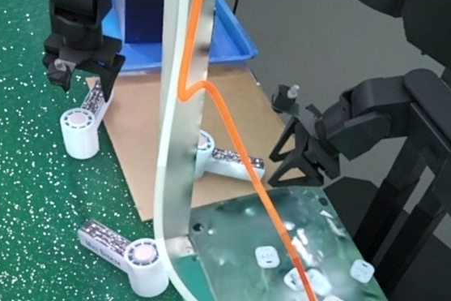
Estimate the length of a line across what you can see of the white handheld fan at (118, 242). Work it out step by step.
Physical span: about 14.8 cm
Edges: (92, 219), (166, 286)
Span in pixels = sqrt((166 - 92)^2 + (286 - 219)^2) = 100 px
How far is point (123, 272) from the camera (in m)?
0.756
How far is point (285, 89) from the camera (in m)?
0.687
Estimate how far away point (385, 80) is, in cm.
69.1
